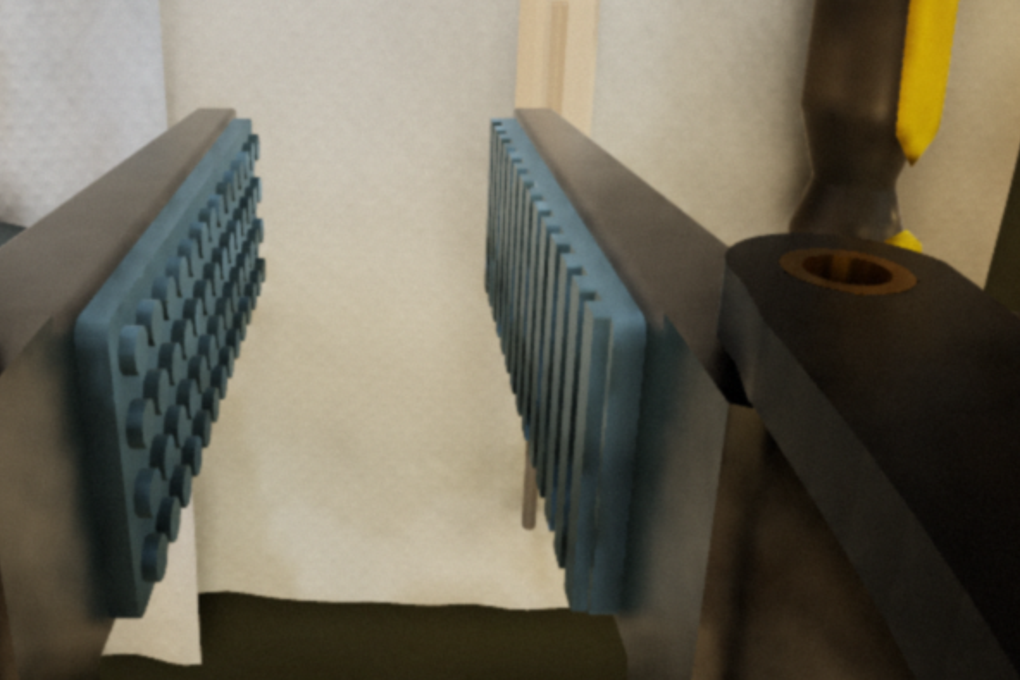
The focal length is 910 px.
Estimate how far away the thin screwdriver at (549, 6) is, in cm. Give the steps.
Actual span ≈ 1.5 cm
Endpoints: (520, 4), (599, 10)
Span in the image = √((599 − 520)² + (10 − 4)²) = 79 px
Depth = focal length × actual span ÷ span in the image = 910 × 1.5 ÷ 79 = 17.3 cm
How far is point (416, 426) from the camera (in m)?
0.217
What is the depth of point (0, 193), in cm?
19.7
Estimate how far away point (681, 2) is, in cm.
18.8
